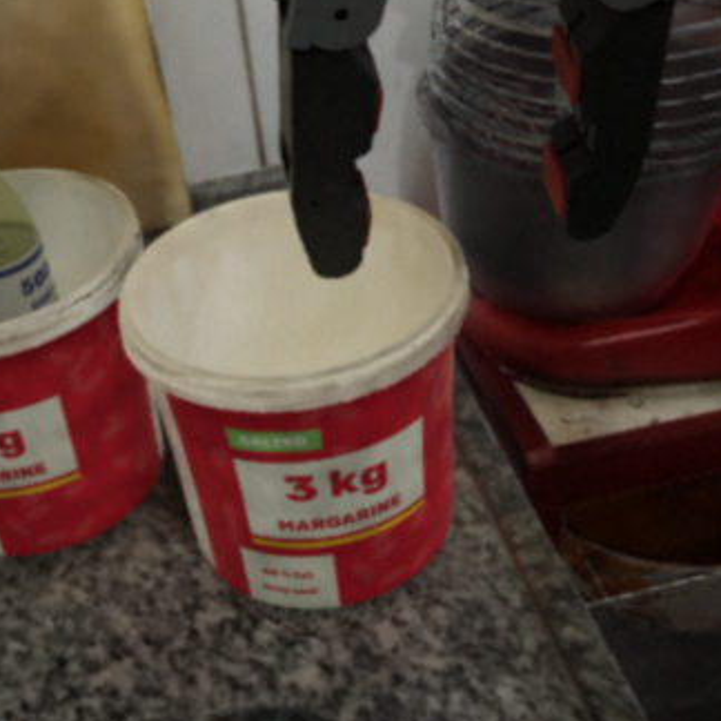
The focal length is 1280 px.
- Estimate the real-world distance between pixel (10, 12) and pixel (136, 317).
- About 37.1 cm.
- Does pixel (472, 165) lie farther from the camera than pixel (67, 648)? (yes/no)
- Yes.
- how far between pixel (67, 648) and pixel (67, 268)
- About 25.1 cm.
